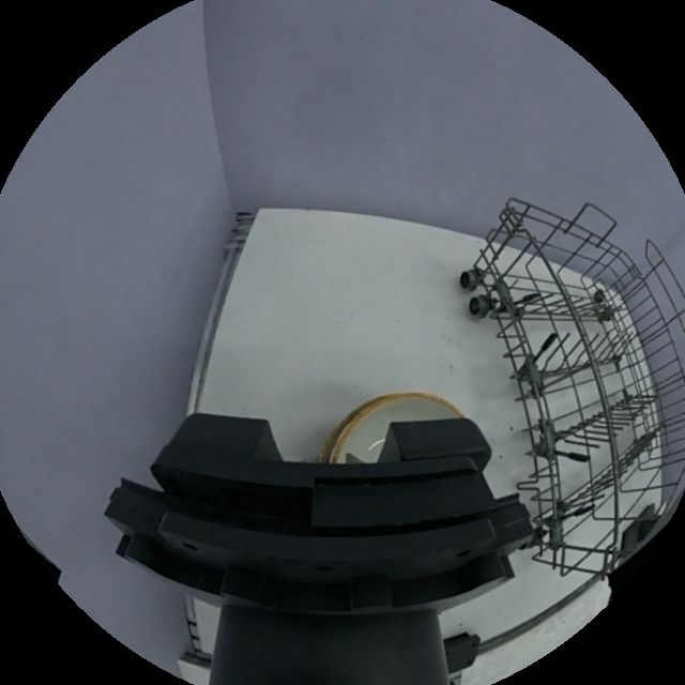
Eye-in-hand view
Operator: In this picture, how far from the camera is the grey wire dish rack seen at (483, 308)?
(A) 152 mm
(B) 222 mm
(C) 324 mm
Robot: (C) 324 mm
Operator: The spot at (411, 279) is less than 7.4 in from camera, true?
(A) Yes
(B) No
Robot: (B) No
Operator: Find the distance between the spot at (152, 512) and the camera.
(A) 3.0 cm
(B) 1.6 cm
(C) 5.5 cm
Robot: (A) 3.0 cm
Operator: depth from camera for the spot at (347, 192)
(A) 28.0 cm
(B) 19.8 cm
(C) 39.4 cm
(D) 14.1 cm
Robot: (C) 39.4 cm
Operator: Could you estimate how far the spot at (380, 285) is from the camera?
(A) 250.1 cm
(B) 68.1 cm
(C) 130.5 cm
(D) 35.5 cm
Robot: (D) 35.5 cm
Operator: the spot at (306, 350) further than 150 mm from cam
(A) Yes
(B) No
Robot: (A) Yes
